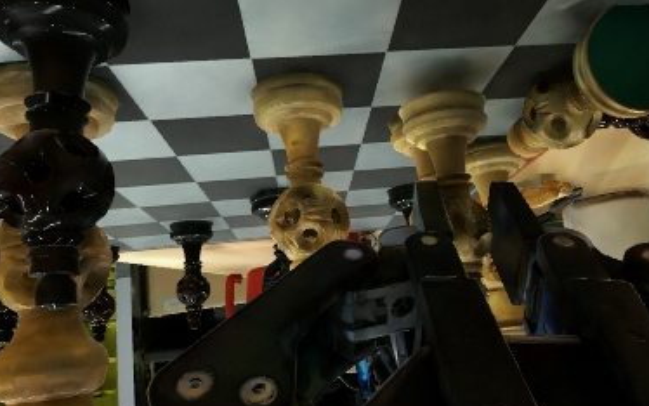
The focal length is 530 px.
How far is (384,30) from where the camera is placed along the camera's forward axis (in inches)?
5.66

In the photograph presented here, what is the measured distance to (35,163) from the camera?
10.5 centimetres

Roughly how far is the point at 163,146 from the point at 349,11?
111 millimetres

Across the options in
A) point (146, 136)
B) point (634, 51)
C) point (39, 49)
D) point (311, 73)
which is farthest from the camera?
point (146, 136)

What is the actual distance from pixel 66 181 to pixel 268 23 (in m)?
0.06

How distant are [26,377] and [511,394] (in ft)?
0.37

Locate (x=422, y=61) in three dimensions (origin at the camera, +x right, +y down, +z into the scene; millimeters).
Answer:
(31, -44, 163)

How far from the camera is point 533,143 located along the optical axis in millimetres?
195

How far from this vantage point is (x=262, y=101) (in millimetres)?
166

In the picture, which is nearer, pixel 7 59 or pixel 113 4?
pixel 113 4

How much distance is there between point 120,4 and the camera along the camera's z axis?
12.1 centimetres

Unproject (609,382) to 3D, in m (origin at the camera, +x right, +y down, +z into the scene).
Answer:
(0.045, 0.028, 0.080)

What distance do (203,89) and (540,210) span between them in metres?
0.46

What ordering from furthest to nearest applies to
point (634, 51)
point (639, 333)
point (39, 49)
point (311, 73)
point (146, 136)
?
point (146, 136), point (311, 73), point (634, 51), point (39, 49), point (639, 333)

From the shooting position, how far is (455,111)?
0.16m

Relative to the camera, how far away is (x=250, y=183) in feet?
0.91

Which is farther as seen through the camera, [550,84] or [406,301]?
[550,84]

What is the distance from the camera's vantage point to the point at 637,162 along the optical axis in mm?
383

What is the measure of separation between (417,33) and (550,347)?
3.64 inches

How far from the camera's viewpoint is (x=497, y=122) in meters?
0.22

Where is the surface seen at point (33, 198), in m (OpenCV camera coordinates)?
(-0.054, -0.001, 0.101)

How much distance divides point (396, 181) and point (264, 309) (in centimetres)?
20.6

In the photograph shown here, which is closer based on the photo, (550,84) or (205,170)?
(550,84)
